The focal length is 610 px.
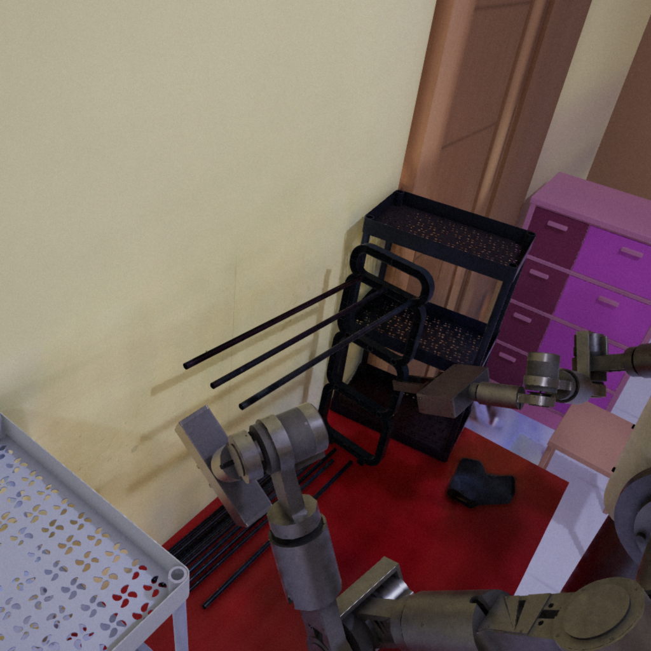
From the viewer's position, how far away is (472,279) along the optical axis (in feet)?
7.486

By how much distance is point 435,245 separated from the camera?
1293 mm

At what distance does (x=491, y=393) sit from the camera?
47.61 inches

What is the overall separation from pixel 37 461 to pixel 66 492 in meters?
0.064

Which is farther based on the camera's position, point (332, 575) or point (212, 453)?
point (212, 453)

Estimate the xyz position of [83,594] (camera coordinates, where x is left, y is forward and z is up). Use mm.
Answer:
(248, 623, -276)

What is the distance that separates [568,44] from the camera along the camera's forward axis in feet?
6.814

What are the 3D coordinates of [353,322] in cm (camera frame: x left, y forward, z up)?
(-7.0, 150.1, 0.7)

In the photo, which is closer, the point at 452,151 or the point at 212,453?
the point at 212,453

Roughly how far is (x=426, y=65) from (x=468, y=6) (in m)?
0.145

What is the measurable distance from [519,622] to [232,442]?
0.335 meters

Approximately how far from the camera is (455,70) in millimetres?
1393

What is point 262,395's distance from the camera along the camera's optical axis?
0.958 m

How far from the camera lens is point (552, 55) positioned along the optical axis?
197.2 centimetres

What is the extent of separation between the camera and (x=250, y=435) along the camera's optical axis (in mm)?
682

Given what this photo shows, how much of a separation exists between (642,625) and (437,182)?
1304 millimetres
